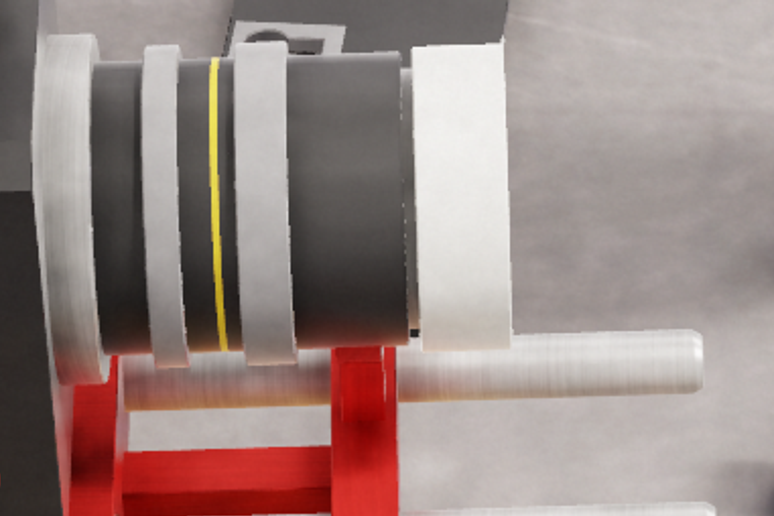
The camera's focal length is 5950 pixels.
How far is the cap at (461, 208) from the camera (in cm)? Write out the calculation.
True size ≈ 5.4 cm
Edge pixels: (456, 44), (466, 351)
Apparent size = sqrt((466 - 456)^2 + (351 - 44)^2) = 307 px
Depth = focal length * true size / apparent size = 5950 * 5.4 / 307 = 104.7 cm
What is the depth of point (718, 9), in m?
1.343
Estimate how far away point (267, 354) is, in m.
1.044
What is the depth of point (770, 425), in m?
1.238
